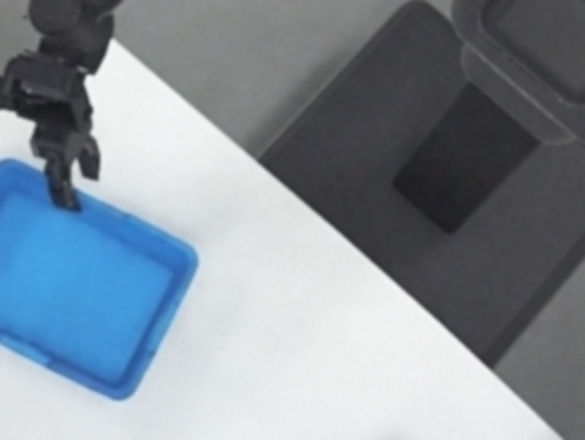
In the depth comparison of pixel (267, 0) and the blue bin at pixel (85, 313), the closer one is the blue bin at pixel (85, 313).
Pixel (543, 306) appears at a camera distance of 278 cm.
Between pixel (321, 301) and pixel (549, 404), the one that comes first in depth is pixel (321, 301).
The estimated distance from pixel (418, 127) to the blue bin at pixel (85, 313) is 91 cm.
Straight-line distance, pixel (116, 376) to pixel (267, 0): 123 cm.
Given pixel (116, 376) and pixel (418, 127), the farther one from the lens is pixel (418, 127).
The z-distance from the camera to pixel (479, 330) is 274 cm.
